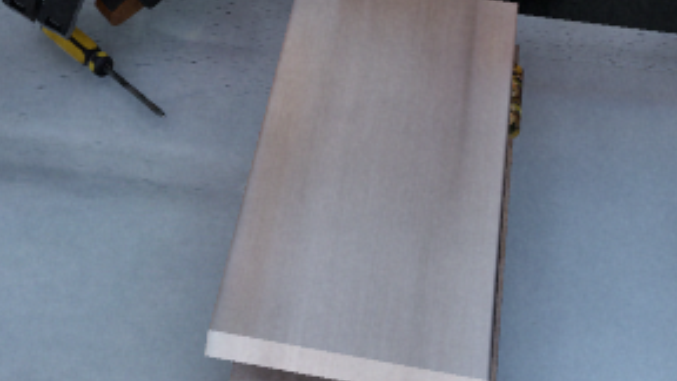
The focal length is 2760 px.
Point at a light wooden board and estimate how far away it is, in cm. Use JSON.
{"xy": [405, 78], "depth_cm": 196.9}
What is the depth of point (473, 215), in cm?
179.9
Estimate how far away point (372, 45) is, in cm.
201.2
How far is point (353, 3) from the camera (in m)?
2.08
